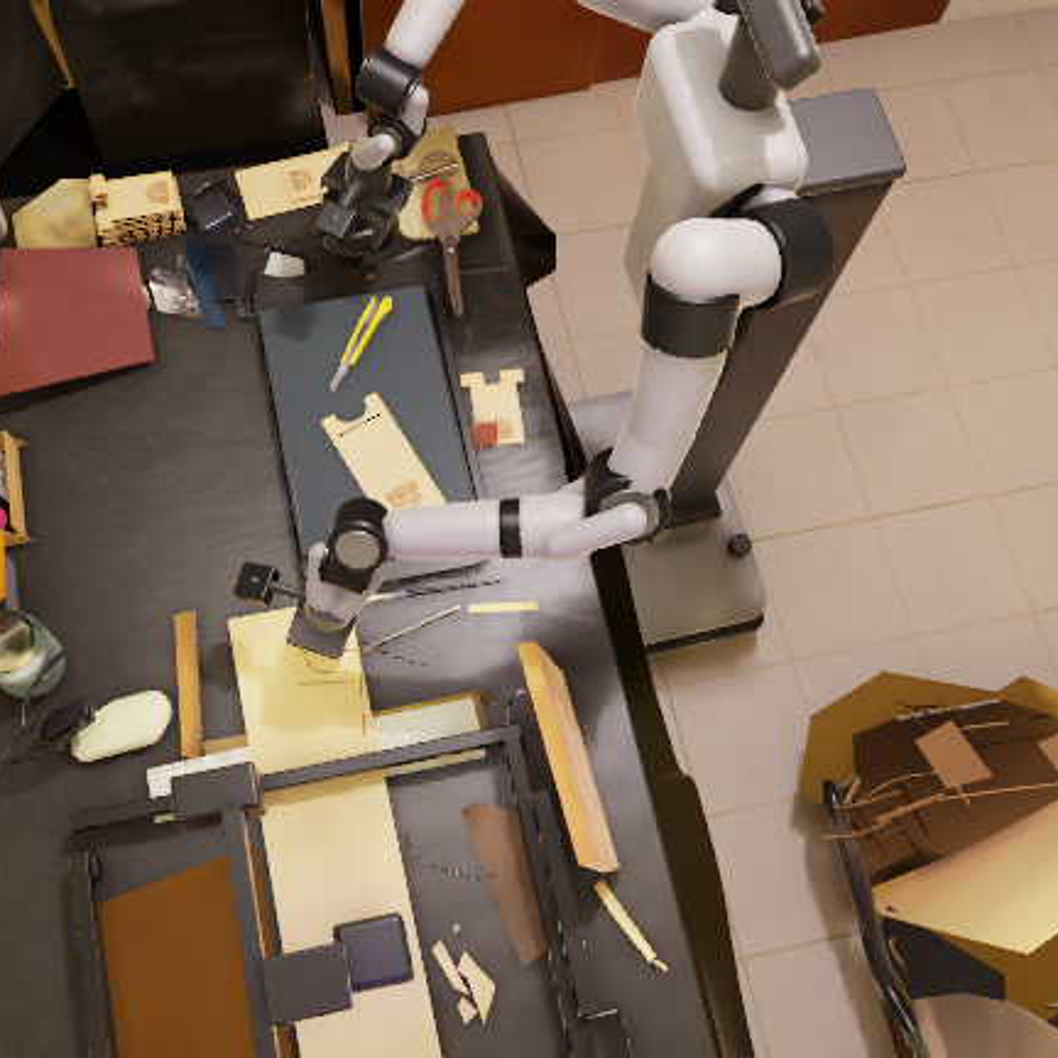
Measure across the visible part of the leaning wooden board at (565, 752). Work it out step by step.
Physical size ≈ 26.4 cm
Edge pixels: (534, 642), (600, 871)
Size in the image = √((600 - 534)² + (871 - 642)²) = 238 px
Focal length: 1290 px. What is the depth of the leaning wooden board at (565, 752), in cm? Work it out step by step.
Distance = focal length · physical size / size in the image = 1290 · 26.4 / 238 = 143.1 cm
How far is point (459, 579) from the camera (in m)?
1.67
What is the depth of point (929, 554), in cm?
251.7
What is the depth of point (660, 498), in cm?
129.5
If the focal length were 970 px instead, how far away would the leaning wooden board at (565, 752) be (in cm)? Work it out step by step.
Distance = focal length · physical size / size in the image = 970 · 26.4 / 238 = 107.6 cm
